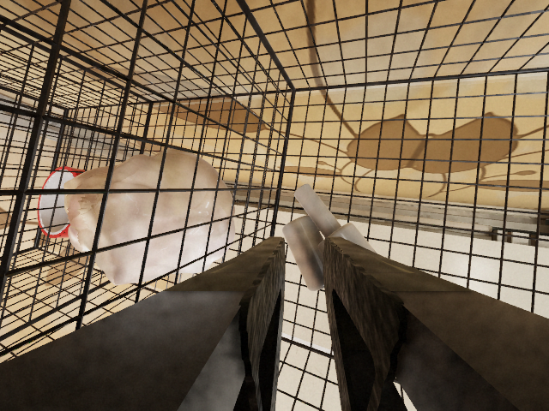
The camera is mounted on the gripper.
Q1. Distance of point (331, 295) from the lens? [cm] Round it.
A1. 6 cm

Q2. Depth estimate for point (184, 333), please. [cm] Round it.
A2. 2 cm

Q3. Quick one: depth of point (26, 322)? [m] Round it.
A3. 0.13 m

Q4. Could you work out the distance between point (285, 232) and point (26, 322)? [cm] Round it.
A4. 15 cm

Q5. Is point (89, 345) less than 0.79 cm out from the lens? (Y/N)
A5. N

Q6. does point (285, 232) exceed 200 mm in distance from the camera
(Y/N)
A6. N

